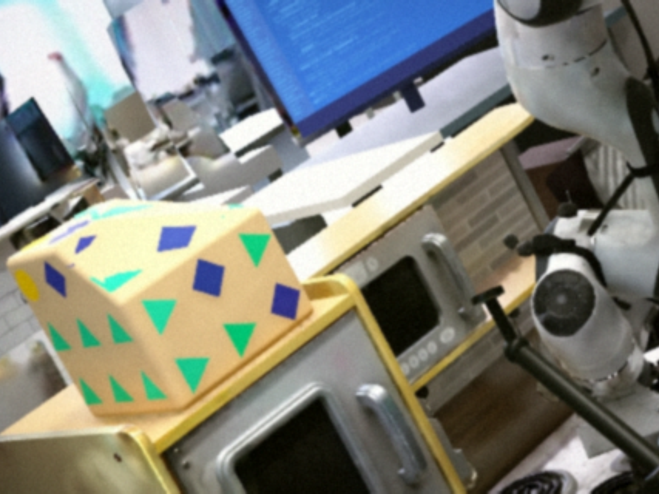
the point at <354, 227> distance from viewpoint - 1.91m
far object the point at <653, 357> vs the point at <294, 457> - the point at <653, 357>
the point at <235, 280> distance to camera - 1.46m
